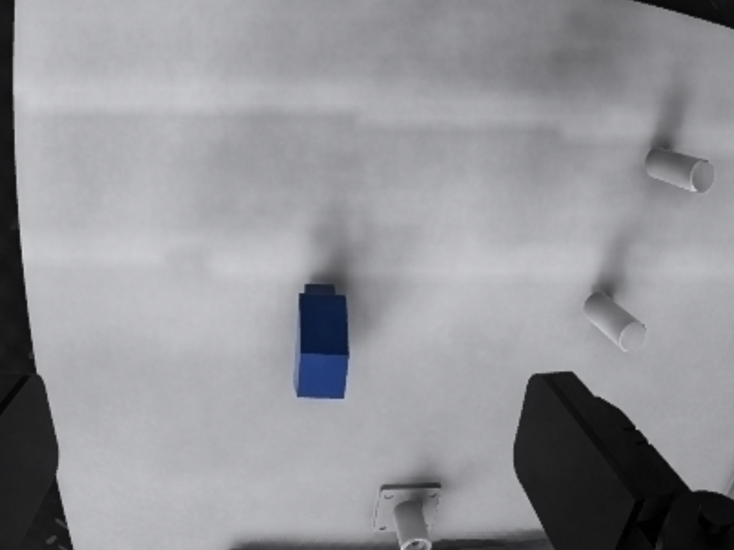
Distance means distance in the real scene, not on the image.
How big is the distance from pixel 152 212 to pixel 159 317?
2.5 centimetres

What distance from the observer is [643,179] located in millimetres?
131

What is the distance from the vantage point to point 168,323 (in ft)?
0.42

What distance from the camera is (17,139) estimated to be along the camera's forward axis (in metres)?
0.11

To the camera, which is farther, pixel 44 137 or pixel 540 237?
pixel 540 237

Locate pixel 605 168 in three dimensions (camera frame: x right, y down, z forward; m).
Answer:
(0.058, -0.025, 0.128)

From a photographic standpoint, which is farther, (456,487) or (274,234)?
(456,487)

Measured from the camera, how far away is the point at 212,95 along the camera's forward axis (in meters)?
0.11

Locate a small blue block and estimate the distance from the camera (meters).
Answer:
(328, 325), 0.112 meters

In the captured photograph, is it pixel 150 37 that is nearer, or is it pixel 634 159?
pixel 150 37

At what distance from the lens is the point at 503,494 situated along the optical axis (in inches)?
6.25

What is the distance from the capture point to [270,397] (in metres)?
0.14

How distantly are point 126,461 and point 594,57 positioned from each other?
0.16m

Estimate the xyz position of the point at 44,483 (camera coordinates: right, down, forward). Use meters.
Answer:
(-0.055, 0.038, 0.084)

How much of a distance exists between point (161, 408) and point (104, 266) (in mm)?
40

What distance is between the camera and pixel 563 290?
0.14 m

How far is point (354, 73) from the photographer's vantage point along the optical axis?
0.11m

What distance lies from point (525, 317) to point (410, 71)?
66 mm
